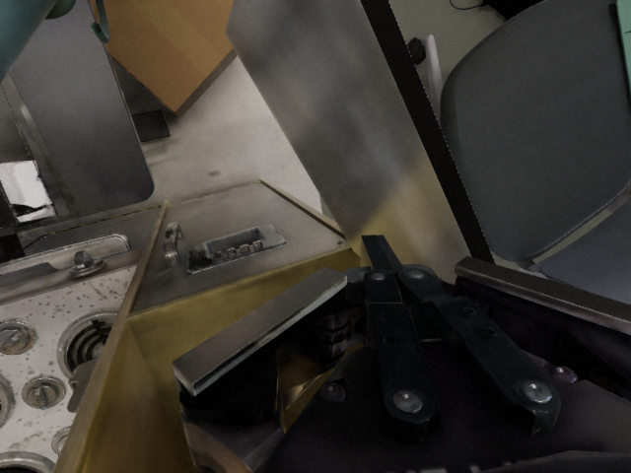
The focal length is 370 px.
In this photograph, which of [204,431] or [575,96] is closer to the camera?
[204,431]

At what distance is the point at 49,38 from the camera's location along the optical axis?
0.329 meters

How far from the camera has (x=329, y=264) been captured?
0.427 meters

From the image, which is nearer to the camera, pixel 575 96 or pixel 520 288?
pixel 520 288

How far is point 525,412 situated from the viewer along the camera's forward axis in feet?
0.247

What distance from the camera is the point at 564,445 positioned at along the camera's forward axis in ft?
0.224

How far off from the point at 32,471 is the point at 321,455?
710mm

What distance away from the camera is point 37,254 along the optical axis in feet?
2.016

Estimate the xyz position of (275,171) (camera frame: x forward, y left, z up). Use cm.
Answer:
(112.8, 12.0, 19.4)

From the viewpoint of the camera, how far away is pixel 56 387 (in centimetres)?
54.2

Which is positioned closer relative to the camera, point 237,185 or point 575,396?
point 575,396

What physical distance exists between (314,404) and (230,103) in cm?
106.9

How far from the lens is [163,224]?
805 millimetres

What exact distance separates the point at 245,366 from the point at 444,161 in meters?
0.103

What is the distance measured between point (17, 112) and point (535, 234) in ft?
2.862

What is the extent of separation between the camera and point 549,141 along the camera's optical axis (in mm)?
742

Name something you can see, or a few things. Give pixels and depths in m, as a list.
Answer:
- stove knob (7, 341): 0.493 m
- hob knob (45, 392): 0.533 m

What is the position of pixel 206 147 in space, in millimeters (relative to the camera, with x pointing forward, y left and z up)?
(1052, 306, 250)
